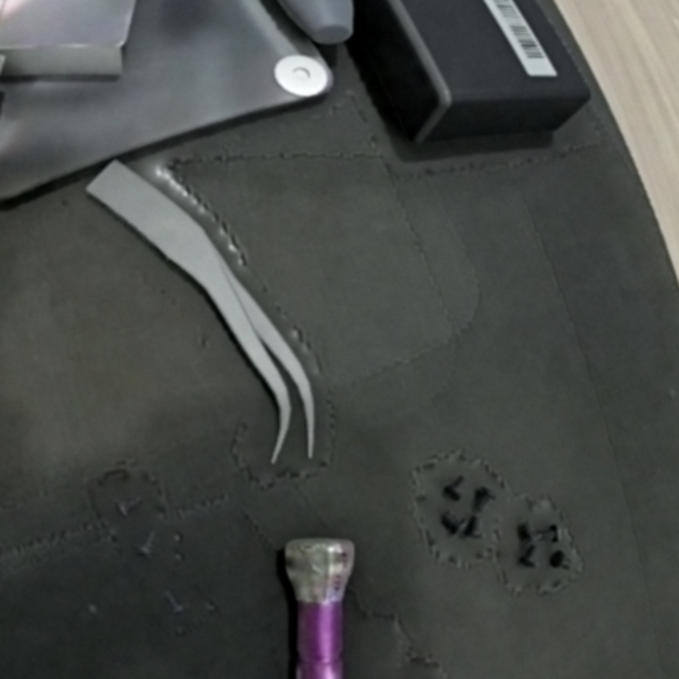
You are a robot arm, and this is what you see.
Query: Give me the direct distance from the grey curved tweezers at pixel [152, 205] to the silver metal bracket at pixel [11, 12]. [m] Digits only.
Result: 0.063
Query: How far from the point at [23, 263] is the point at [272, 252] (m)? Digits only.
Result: 0.054
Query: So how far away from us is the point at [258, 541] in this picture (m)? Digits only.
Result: 0.110
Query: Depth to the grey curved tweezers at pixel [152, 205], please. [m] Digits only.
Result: 0.118
